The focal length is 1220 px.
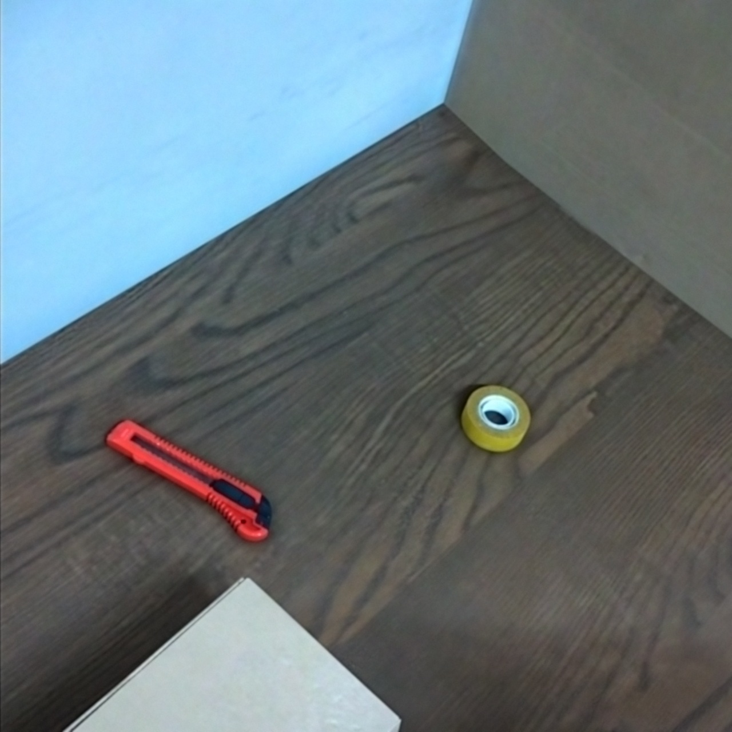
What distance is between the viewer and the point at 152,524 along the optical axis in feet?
3.033

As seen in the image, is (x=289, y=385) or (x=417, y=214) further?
(x=417, y=214)

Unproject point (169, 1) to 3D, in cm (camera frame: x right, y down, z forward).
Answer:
(-13.5, -25.1, 84.0)

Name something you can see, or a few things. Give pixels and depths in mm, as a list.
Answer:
- red box cutter (160, 460): 946 mm

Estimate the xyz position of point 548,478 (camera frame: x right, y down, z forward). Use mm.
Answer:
(152, 94, 1021)

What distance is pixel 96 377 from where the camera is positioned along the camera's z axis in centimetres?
99.4

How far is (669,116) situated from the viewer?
3.524 ft

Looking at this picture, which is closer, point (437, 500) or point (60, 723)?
point (60, 723)

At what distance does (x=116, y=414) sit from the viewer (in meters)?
0.976

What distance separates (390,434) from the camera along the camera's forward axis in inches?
40.01

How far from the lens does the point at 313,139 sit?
44.35 inches

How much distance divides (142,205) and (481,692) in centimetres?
46.4

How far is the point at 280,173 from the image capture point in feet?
3.684

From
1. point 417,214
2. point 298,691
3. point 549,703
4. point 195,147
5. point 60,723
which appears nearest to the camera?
point 298,691

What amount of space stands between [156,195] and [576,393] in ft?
1.320

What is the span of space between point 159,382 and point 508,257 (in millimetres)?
366

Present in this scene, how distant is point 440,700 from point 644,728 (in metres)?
0.156

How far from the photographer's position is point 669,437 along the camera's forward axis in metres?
1.072
